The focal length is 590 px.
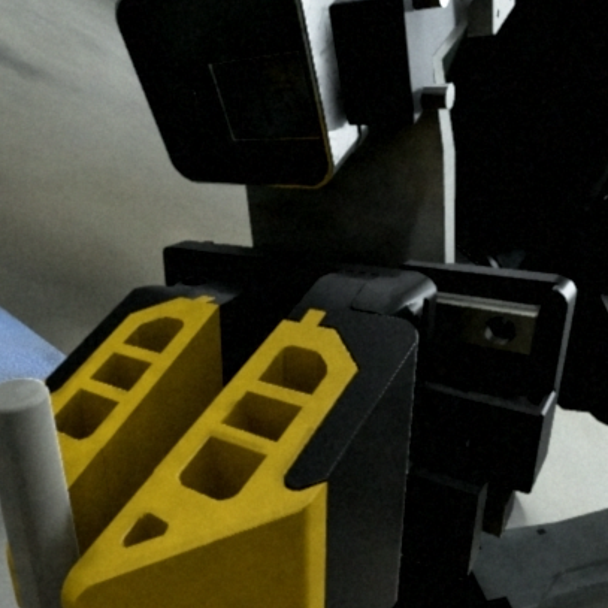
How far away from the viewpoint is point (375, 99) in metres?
0.109

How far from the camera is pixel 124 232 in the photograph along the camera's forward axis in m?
0.809

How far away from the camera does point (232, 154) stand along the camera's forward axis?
0.124m

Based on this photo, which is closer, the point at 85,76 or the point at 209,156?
the point at 209,156

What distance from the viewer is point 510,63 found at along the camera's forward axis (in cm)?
17.2

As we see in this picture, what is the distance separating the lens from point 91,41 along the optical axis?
1.667 meters

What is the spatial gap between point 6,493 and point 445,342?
0.099 m

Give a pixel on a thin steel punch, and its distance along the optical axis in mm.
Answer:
(33,526), 73 mm

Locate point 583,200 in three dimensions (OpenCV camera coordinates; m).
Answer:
(0.079, -0.029, 0.189)

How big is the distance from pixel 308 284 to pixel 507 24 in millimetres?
94

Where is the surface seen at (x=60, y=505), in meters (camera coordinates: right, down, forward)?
(-0.033, 0.027, 0.075)

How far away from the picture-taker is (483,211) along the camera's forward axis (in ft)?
0.639

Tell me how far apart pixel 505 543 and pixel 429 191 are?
0.285m

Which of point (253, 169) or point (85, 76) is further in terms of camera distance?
point (85, 76)

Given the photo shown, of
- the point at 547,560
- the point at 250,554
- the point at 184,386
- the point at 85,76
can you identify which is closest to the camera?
the point at 250,554

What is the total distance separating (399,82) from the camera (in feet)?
0.346

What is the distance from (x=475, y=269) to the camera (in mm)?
135

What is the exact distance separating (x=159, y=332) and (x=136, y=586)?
0.058 metres
